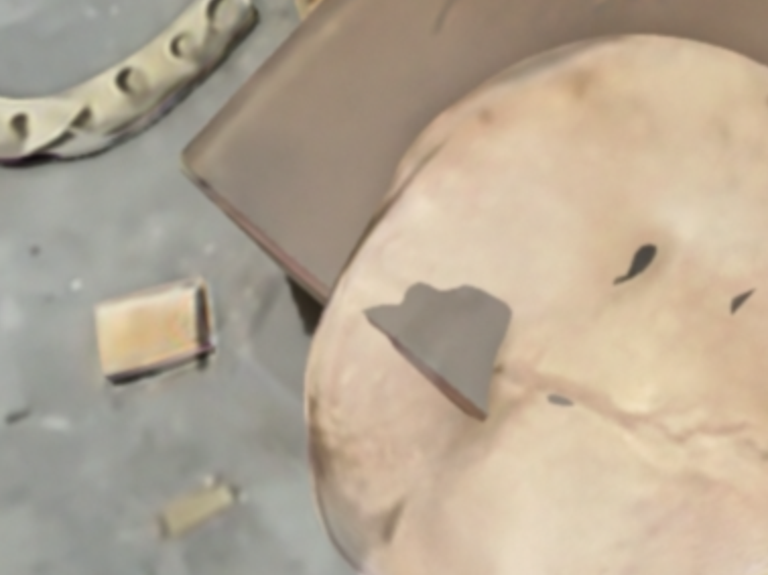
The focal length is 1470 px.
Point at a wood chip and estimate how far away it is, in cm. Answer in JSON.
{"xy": [183, 303], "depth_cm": 52.3}
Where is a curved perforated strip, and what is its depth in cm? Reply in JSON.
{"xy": [55, 116], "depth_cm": 55.3}
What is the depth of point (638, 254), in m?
0.403
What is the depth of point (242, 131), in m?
0.438
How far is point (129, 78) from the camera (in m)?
0.552
